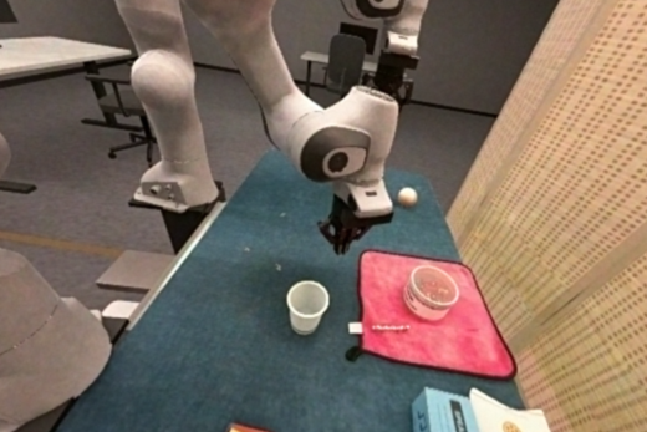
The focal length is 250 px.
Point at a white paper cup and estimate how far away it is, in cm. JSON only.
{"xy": [311, 298], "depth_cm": 53.3}
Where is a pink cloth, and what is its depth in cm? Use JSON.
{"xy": [381, 293], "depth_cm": 61.1}
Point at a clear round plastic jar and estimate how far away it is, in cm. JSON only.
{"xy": [416, 306], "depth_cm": 56.4}
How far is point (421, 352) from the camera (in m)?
0.511
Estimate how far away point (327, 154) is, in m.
0.337
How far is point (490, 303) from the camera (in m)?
1.331
